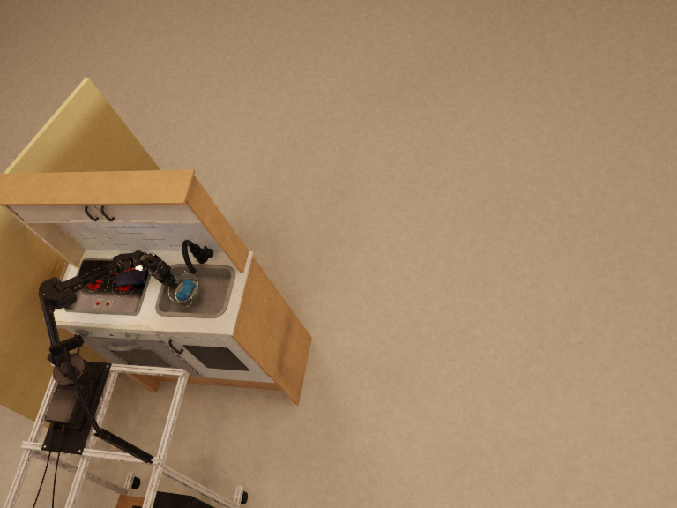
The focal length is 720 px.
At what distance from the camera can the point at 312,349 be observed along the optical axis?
2791 millimetres

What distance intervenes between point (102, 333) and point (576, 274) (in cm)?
168.5

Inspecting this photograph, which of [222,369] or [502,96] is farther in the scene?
[502,96]

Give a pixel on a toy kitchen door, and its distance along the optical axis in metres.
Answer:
(228, 357), 2.327 metres

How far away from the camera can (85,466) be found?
6.775 feet

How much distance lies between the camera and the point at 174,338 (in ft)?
7.401

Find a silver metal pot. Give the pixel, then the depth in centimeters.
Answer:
[184,276], 224.2 centimeters

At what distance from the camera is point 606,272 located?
263.9cm

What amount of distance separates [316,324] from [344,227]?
1.476 feet

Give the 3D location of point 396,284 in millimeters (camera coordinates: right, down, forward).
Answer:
(227, 119, 2839)

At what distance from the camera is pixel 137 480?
2680 millimetres

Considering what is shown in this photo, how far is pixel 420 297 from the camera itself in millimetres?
2782

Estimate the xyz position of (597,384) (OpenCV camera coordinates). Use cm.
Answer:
(87.5, 44.0, 245.0)

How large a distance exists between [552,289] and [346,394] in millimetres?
848

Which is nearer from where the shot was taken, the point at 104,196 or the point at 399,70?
the point at 104,196

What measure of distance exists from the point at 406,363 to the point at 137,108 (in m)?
2.054

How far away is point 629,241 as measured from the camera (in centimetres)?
267.6

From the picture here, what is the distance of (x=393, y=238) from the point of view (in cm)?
294.8

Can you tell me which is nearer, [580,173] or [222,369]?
[222,369]
